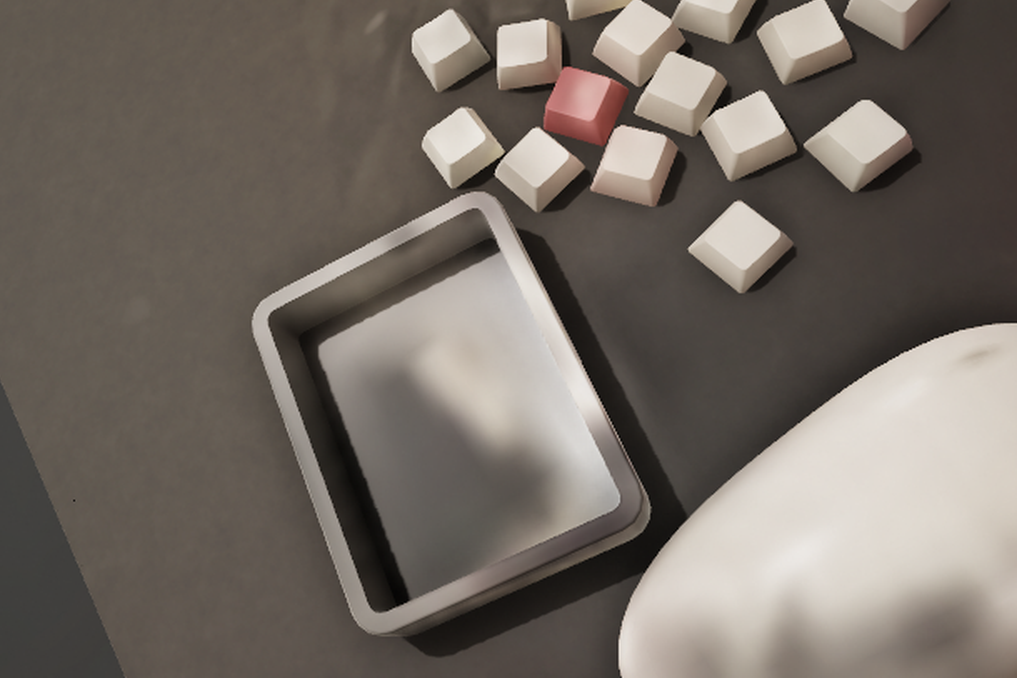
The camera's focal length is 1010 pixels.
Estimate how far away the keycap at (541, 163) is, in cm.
28.2
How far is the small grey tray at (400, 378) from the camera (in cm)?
25.8
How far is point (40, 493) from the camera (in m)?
0.309
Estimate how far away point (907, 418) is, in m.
0.205
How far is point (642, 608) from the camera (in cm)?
22.5
